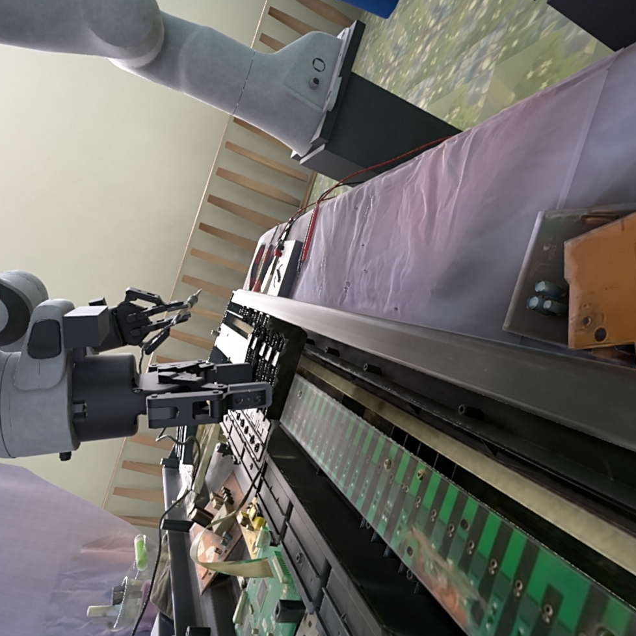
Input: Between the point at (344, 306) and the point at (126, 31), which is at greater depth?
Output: The point at (126, 31)
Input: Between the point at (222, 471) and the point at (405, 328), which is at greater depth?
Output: The point at (222, 471)
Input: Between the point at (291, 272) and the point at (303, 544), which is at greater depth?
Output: The point at (291, 272)
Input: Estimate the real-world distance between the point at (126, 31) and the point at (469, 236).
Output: 0.58 metres
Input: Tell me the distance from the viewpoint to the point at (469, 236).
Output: 0.34 metres
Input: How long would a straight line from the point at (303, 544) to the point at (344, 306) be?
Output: 0.25 metres
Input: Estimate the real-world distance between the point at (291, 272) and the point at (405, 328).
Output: 0.42 metres
